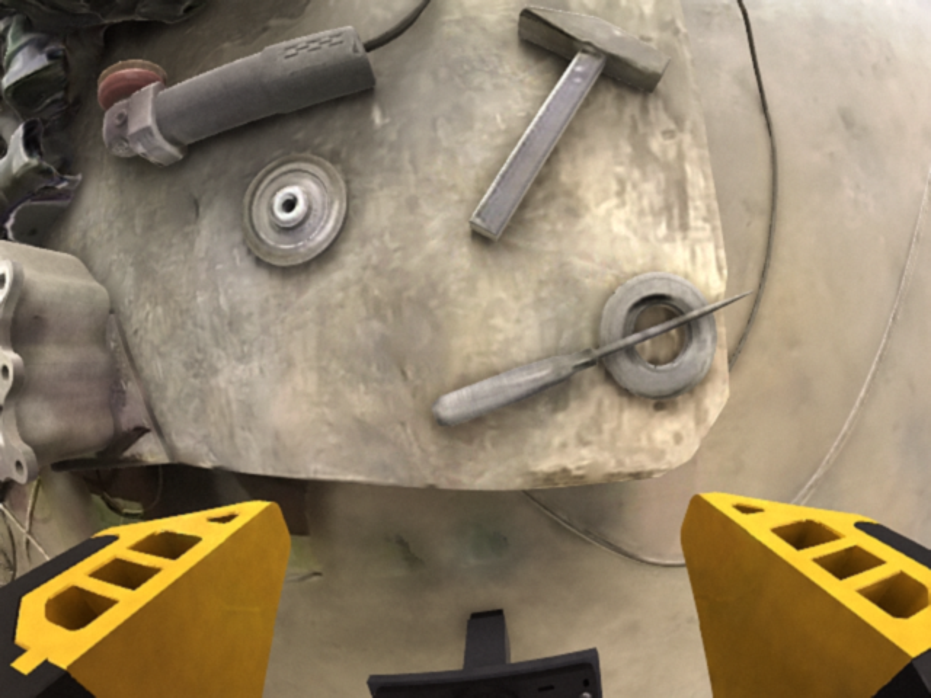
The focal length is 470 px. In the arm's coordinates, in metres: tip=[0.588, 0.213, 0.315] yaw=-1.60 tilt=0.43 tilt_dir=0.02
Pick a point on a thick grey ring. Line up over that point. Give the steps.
Thick grey ring: pixel (633, 364)
Going straight down, the gripper lands at: (488, 398)
Offset right in the picture ≈ 0.110 m
Offset up in the picture ≈ 0.020 m
Picture right, in the arm's axes = (cos(yaw), sin(yaw)) = (cos(-1.60), sin(-1.60)) = (-0.029, -1.000)
Picture up, in the arm's axes = (-sin(yaw), cos(yaw)) = (1.000, -0.029)
Move = offset right × picture right + offset up × picture up = 0.110 × (-0.029, -1.000) + 0.020 × (1.000, -0.029) = (0.017, -0.111) m
Goal = tip + move = (0.588, 0.213) + (0.017, -0.111) = (0.605, 0.102) m
Distance to move = √(0.017² + (-0.111)²) = 0.112 m
Already lined up (within 0.02 m)? 0.112 ≥ 0.02, so no
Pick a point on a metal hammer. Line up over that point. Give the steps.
Metal hammer: pixel (610, 55)
Going straight down, the gripper lands at: (488, 398)
Offset right in the picture ≈ 0.109 m
Offset up in the picture ≈ 0.272 m
Picture right, in the arm's axes = (cos(yaw), sin(yaw)) = (cos(-1.60), sin(-1.60)) = (-0.029, -1.000)
Picture up, in the arm's axes = (-sin(yaw), cos(yaw)) = (1.000, -0.029)
Move = offset right × picture right + offset up × picture up = 0.109 × (-0.029, -1.000) + 0.272 × (1.000, -0.029) = (0.269, -0.117) m
Goal = tip + move = (0.588, 0.213) + (0.269, -0.117) = (0.857, 0.096) m
Distance to move = √(0.269² + (-0.117)²) = 0.293 m
Already lined up (within 0.02 m)? 0.293 ≥ 0.02, so no
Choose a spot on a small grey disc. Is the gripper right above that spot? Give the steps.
Small grey disc: pixel (280, 191)
Going straight down, the gripper lands at: (488, 398)
Offset right in the picture ≈ -0.166 m
Offset up in the picture ≈ 0.168 m
Picture right, in the arm's axes = (cos(yaw), sin(yaw)) = (cos(-1.60), sin(-1.60)) = (-0.029, -1.000)
Picture up, in the arm's axes = (-sin(yaw), cos(yaw)) = (1.000, -0.029)
Move = offset right × picture right + offset up × picture up = -0.166 × (-0.029, -1.000) + 0.168 × (1.000, -0.029) = (0.173, 0.161) m
Goal = tip + move = (0.588, 0.213) + (0.173, 0.161) = (0.761, 0.374) m
Distance to move = √(0.173² + 0.161²) = 0.236 m
Lined up (within 0.02 m)? 0.236 ≥ 0.02, so no
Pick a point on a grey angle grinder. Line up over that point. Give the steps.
Grey angle grinder: pixel (312, 77)
Going straight down, the gripper lands at: (488, 398)
Offset right in the picture ≈ -0.131 m
Offset up in the picture ≈ 0.253 m
Picture right, in the arm's axes = (cos(yaw), sin(yaw)) = (cos(-1.60), sin(-1.60)) = (-0.029, -1.000)
Picture up, in the arm's axes = (-sin(yaw), cos(yaw)) = (1.000, -0.029)
Move = offset right × picture right + offset up × picture up = -0.131 × (-0.029, -1.000) + 0.253 × (1.000, -0.029) = (0.257, 0.124) m
Goal = tip + move = (0.588, 0.213) + (0.257, 0.124) = (0.845, 0.337) m
Distance to move = √(0.257² + 0.124²) = 0.285 m
Already lined up (within 0.02 m)? 0.285 ≥ 0.02, so no
